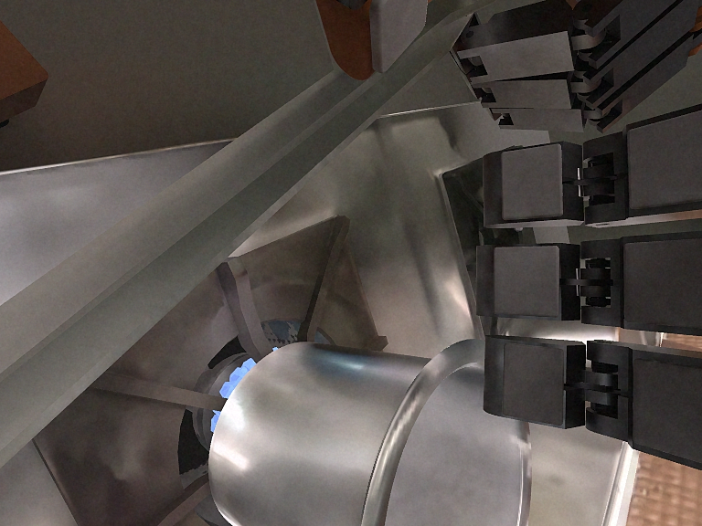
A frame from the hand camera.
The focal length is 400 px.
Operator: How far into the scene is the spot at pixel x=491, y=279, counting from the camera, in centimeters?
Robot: 15.5
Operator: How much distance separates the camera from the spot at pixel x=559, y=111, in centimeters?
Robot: 27.3
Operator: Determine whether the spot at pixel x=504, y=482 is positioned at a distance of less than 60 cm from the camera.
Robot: yes
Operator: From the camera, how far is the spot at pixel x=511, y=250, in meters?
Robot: 0.150
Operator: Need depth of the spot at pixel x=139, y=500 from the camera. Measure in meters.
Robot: 0.340
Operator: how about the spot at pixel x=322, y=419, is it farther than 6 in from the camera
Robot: yes
